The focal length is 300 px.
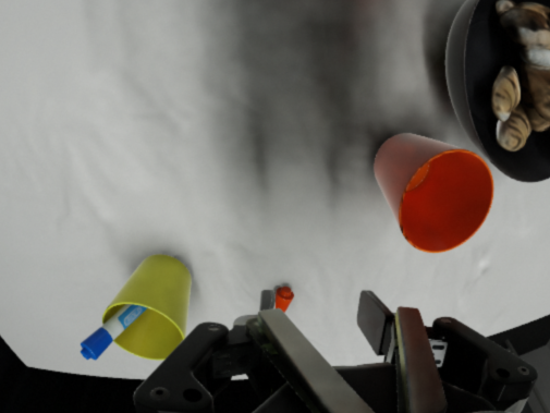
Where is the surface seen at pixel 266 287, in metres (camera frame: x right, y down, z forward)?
(-0.009, 0.085, 0.309)

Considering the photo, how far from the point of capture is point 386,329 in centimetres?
12.7

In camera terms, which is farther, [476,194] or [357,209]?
[357,209]

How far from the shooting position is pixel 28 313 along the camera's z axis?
331mm

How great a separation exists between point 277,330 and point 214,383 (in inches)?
1.52

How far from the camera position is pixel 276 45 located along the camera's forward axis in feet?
0.69

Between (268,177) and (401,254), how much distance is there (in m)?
0.16

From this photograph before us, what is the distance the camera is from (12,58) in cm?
18.8

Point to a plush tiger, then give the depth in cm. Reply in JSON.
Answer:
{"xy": [539, 111], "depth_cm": 16.7}

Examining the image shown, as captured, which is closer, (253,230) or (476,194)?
(476,194)

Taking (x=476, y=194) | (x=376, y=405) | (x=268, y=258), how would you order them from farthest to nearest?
(x=268, y=258) → (x=476, y=194) → (x=376, y=405)

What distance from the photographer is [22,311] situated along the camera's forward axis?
330 mm

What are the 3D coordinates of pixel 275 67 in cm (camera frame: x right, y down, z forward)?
(0.0, -10.8, 21.6)

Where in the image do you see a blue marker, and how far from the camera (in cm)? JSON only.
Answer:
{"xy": [130, 317], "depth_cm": 23.0}

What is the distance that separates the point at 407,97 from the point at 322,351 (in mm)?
317

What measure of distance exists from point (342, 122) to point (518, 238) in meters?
0.28

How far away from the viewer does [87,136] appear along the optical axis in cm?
23.2

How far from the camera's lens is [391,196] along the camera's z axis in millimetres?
194

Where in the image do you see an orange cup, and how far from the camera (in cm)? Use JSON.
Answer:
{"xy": [429, 179], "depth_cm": 24.8}

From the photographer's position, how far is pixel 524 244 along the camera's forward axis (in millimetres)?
296
